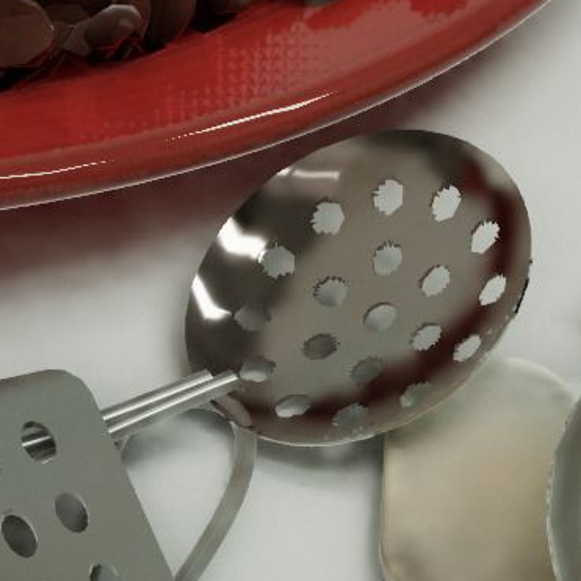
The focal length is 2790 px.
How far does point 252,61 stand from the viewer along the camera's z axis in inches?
14.60

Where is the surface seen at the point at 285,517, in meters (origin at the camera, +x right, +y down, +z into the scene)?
(-0.001, 0.027, 0.327)

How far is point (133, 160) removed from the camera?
34.5 centimetres

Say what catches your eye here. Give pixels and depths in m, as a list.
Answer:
- steel slotted spoon (287,340): 0.349 m

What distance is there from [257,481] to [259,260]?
0.116 ft

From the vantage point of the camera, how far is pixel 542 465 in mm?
329

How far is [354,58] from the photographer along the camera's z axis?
0.364 metres

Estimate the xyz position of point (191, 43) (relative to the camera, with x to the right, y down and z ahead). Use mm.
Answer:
(-13, -34, 384)

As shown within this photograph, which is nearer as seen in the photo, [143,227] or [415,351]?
[415,351]

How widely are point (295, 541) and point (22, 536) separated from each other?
32 millimetres

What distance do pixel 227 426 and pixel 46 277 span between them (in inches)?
1.54

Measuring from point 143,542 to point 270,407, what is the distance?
3.8cm

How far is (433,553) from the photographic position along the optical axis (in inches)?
12.45

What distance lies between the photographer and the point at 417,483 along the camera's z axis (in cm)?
32.6

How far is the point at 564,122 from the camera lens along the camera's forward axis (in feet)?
1.302

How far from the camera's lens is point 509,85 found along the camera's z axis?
1.329ft
